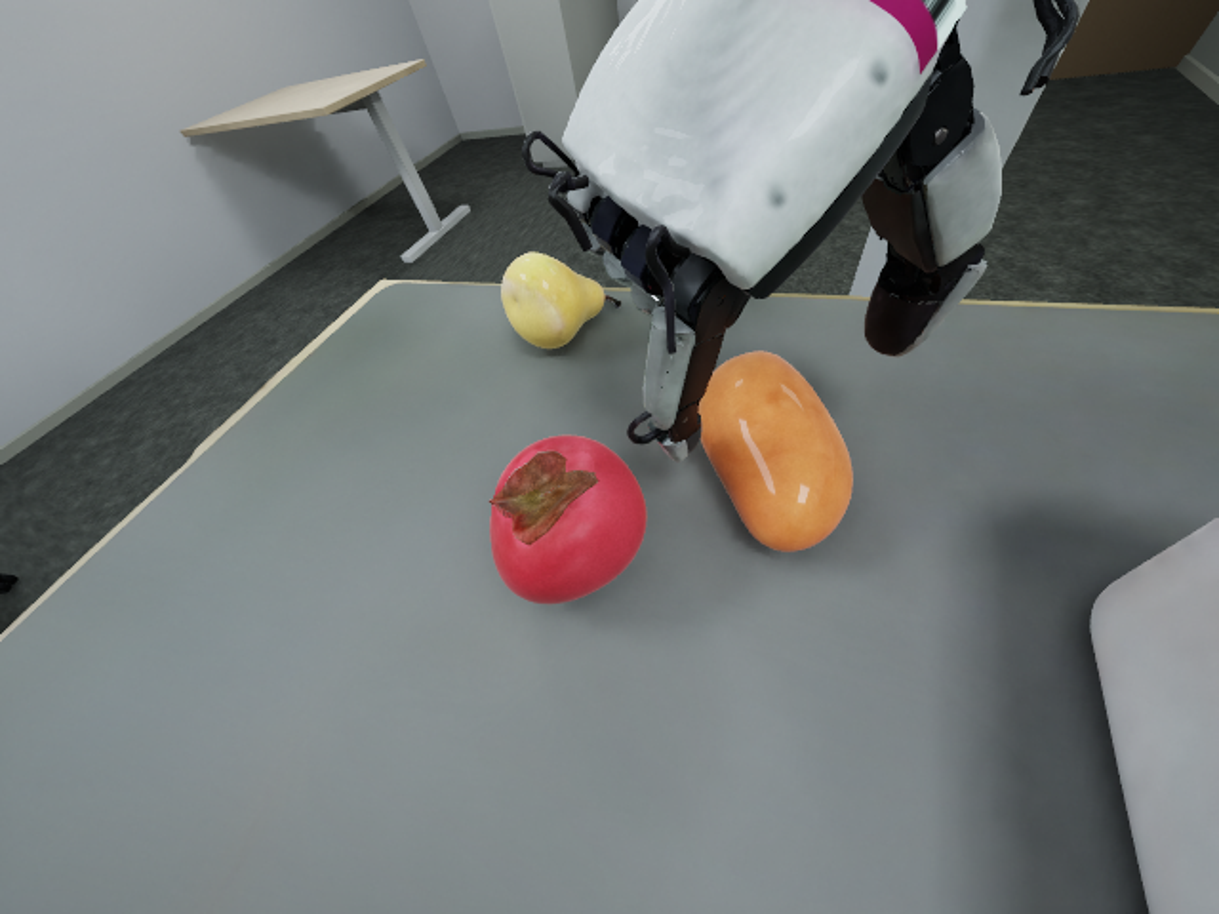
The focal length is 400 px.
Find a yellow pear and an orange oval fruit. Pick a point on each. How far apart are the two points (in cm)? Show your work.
Yellow pear: pixel (545, 296), depth: about 29.2 cm
Orange oval fruit: pixel (764, 421), depth: about 19.4 cm
Offset in the image plane: about 15.8 cm
Depth offset = 29.2 - 19.4 = 9.8 cm
Total distance = sqrt(offset in the image plane^2 + depth offset^2) = sqrt(15.8^2 + 9.8^2) = 18.6 cm
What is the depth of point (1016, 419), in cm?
22.9
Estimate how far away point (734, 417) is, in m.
0.20
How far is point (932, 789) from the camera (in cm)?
14.8
